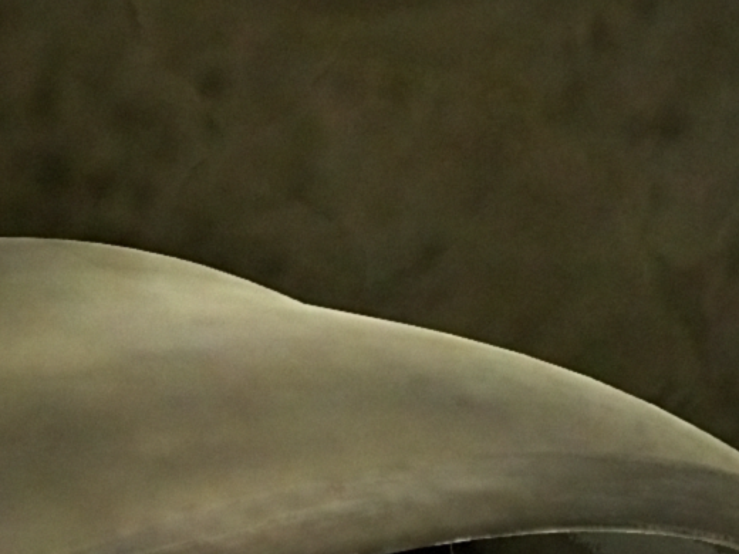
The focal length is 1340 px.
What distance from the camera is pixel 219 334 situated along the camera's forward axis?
74 millimetres

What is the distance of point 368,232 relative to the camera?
0.162 metres

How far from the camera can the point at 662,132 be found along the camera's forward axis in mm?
182

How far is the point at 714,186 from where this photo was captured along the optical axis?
0.193 m

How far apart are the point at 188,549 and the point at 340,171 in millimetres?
103

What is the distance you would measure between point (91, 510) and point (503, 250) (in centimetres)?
12.5

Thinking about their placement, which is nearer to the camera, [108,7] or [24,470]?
[24,470]

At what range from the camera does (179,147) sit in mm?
142

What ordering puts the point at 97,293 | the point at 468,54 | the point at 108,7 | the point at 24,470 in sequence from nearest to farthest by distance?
the point at 24,470
the point at 97,293
the point at 108,7
the point at 468,54

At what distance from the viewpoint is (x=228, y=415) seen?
0.063 m

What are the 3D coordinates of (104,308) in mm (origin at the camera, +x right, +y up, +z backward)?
(-16, -2, -81)

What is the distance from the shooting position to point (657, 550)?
0.391ft

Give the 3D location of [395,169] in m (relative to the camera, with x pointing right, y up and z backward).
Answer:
(0.003, 0.013, -0.160)

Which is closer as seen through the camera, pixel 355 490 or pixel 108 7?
pixel 355 490

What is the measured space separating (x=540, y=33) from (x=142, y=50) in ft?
0.169

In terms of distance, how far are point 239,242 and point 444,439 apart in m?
0.090

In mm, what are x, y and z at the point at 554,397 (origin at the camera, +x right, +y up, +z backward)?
(10, -7, -76)

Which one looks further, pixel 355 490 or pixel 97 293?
pixel 97 293

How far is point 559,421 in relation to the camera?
72 millimetres

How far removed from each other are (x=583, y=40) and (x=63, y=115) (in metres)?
0.067

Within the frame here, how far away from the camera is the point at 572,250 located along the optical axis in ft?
0.602

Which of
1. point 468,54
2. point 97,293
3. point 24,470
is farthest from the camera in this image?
point 468,54

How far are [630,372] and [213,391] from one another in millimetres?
147
